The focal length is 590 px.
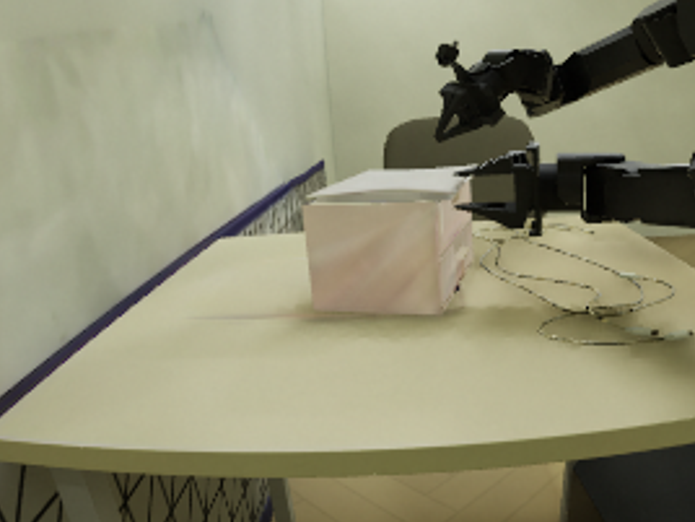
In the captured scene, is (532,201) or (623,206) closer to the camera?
(623,206)

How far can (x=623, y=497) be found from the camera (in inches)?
38.93

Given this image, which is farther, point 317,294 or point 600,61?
point 600,61

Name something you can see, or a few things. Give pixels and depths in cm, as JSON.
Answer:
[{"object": "pinkish white drawer box", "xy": [413, 271], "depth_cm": 67.0}]

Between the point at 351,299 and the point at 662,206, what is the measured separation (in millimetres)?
371

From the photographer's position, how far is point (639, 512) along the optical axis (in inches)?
36.83

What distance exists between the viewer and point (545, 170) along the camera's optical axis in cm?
62.7

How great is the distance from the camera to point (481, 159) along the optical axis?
1983mm

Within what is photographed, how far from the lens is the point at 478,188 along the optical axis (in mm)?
1984

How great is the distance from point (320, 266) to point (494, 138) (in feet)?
4.741

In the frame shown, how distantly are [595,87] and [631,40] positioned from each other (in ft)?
0.444

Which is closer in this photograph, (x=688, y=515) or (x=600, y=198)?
(x=600, y=198)

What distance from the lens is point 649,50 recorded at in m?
0.896

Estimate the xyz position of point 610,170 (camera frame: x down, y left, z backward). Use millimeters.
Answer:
(-95, -275, -574)

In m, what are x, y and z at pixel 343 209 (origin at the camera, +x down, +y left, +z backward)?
(-0.060, 0.005, -0.681)

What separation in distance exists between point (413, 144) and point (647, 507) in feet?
4.589

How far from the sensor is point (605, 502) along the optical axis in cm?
98.6

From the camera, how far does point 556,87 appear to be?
105.2 centimetres
